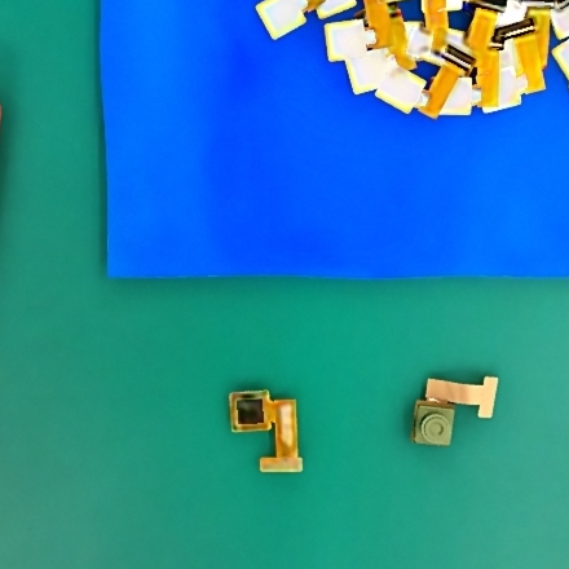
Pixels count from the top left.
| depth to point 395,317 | 8.3 inches |
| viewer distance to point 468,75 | 7.9 inches |
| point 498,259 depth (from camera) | 8.2 inches |
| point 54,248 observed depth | 8.1 inches |
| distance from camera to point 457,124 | 8.0 inches |
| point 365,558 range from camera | 8.5 inches |
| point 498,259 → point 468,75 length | 1.6 inches |
